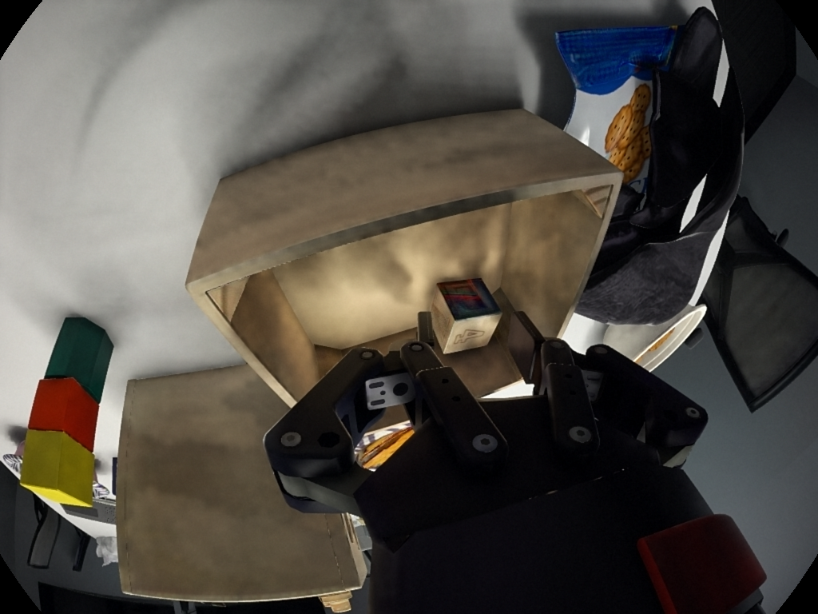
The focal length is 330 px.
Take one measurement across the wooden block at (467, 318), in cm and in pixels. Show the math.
Real size ~ 4.0 cm
Endpoints: (459, 280), (473, 347)
Size in pixels = sqrt((473 - 459)**2 + (347 - 280)**2) = 68 px
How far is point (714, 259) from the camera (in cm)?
32.2
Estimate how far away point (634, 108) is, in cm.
10.7
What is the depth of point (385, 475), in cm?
7.0
